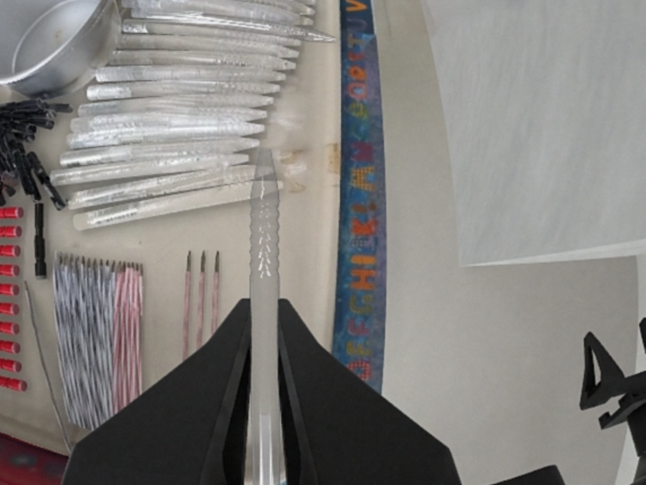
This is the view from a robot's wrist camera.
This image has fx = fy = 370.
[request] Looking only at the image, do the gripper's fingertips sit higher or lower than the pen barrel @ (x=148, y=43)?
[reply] In the image, the gripper's fingertips appear lower than the pen barrel @ (x=148, y=43).
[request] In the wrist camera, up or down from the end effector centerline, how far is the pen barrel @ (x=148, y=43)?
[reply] Relative to where the jaws point in the wrist view, the pen barrel @ (x=148, y=43) is 3.3 inches up.
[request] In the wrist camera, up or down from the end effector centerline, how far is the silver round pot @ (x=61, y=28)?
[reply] Relative to where the jaws point in the wrist view, the silver round pot is 4.2 inches up.
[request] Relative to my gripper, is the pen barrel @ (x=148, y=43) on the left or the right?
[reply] With respect to the fingers, the pen barrel @ (x=148, y=43) is located on the left.
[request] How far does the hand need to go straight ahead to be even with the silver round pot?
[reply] The forward offset of the silver round pot from the gripper's fingertips along the gripper's pointing direction is 7.4 inches.
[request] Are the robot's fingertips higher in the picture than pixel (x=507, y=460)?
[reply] Yes.
